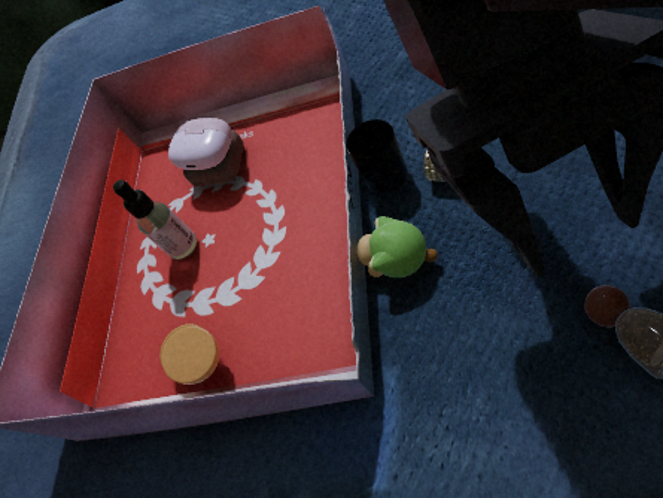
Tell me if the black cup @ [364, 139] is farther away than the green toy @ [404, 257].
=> Yes
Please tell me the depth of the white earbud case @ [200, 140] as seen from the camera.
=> 47.6 cm
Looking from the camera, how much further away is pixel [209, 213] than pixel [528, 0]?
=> 33.0 cm
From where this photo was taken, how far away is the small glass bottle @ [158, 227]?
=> 43.9 cm
